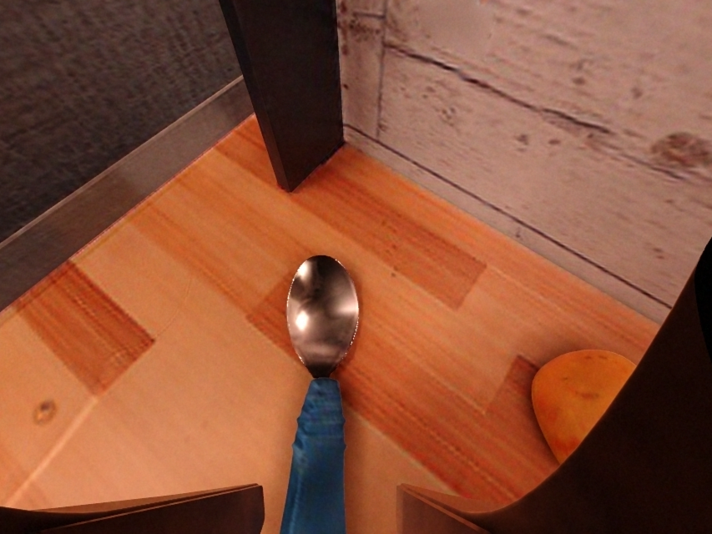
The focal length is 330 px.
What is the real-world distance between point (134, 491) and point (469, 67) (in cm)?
19.6

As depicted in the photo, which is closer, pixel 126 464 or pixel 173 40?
pixel 126 464

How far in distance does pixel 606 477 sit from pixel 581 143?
0.122 m

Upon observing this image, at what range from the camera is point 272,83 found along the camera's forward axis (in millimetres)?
124

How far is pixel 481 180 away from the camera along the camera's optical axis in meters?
0.148

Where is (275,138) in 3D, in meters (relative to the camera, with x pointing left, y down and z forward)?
(0.034, -0.056, 0.143)

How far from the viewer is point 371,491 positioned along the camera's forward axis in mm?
121

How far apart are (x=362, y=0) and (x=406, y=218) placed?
9.2 cm

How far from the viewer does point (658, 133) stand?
9.2cm

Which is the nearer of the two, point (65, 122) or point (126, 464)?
point (126, 464)

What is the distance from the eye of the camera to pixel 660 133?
0.300ft

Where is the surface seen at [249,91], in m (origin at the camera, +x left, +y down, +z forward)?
(0.040, -0.067, 0.126)

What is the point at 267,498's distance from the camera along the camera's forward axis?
12.2 centimetres

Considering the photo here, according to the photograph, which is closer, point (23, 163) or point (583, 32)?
point (583, 32)

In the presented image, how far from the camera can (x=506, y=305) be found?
14.9 centimetres

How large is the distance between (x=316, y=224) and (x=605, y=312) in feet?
0.471

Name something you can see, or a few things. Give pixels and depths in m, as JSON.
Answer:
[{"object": "spoon", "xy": [310, 317], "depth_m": 0.148}]

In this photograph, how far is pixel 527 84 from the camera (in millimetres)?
105
